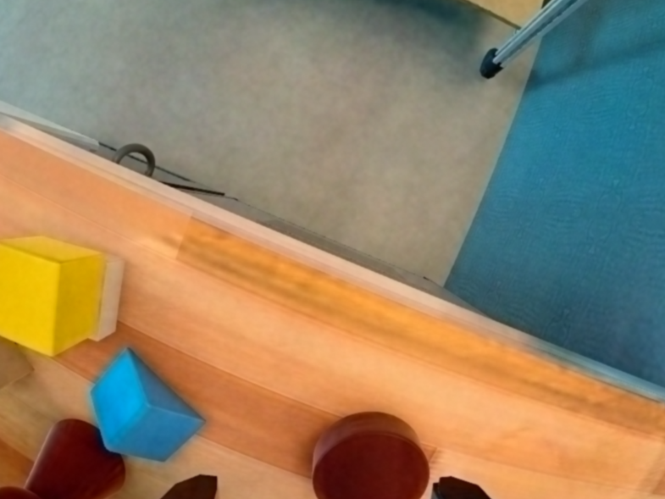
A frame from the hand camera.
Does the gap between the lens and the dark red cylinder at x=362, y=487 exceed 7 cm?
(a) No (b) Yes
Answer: (b) Yes
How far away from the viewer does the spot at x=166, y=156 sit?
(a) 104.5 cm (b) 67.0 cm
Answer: (b) 67.0 cm
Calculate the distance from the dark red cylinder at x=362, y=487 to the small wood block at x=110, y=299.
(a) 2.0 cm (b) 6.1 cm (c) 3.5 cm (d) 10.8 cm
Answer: (d) 10.8 cm
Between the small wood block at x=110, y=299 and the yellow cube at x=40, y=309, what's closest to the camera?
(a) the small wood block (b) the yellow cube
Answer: (b) the yellow cube
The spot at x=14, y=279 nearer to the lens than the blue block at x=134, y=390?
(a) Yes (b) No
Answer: (a) Yes
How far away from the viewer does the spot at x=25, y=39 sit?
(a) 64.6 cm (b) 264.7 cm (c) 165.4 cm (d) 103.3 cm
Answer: (a) 64.6 cm
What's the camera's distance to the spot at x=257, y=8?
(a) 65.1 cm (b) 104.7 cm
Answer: (a) 65.1 cm
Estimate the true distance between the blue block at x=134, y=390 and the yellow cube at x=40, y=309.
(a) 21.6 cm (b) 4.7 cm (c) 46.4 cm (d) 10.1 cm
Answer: (b) 4.7 cm
